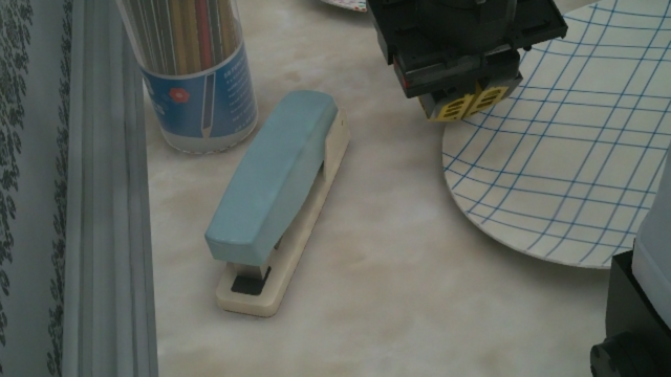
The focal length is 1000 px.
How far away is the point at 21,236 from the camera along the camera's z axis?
23.84 inches

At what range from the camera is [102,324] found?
0.640 m

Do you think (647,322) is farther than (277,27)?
No

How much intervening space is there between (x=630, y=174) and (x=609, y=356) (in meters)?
0.228

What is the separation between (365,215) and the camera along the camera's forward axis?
2.015 feet

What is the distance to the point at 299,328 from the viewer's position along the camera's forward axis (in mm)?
560

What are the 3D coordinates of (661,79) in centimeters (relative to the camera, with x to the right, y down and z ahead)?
(20.5, -6.9, 62.8)

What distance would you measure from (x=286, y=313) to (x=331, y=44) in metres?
0.247

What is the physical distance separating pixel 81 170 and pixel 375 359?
0.314m

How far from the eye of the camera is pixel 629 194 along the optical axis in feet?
1.858

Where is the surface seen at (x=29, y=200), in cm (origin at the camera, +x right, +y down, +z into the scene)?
(-19.6, 0.8, 64.1)

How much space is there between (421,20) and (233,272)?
0.180 meters

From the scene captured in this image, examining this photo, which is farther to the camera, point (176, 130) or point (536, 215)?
point (176, 130)

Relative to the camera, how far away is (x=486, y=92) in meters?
0.604

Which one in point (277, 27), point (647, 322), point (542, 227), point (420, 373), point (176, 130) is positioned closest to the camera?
point (647, 322)

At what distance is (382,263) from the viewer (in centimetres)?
58.6

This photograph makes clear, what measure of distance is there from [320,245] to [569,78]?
0.673 feet

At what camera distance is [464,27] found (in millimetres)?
547

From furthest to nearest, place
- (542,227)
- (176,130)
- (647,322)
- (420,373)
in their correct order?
1. (176,130)
2. (542,227)
3. (420,373)
4. (647,322)

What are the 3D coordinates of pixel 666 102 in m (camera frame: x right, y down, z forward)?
(0.202, -0.053, 0.611)

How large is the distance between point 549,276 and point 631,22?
215 millimetres

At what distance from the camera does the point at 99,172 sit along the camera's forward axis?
2.431 feet

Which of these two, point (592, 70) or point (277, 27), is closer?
point (592, 70)
